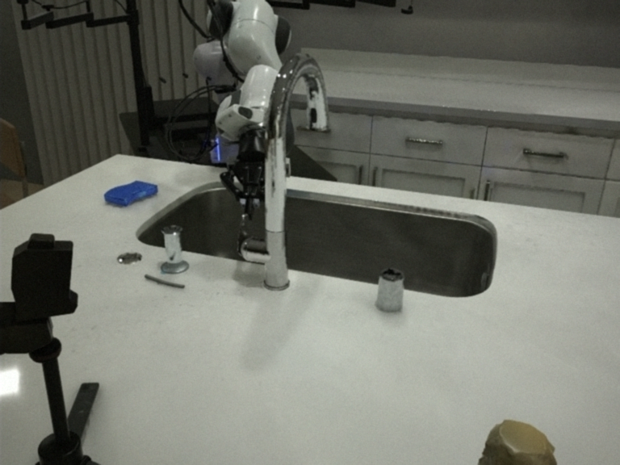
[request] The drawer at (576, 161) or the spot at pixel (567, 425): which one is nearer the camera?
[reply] the spot at pixel (567, 425)
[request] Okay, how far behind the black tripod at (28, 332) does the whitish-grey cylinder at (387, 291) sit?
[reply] 0.431 metres
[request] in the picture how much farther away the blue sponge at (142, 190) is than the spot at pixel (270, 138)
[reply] 0.481 metres
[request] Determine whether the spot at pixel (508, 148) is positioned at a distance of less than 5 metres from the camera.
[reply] yes
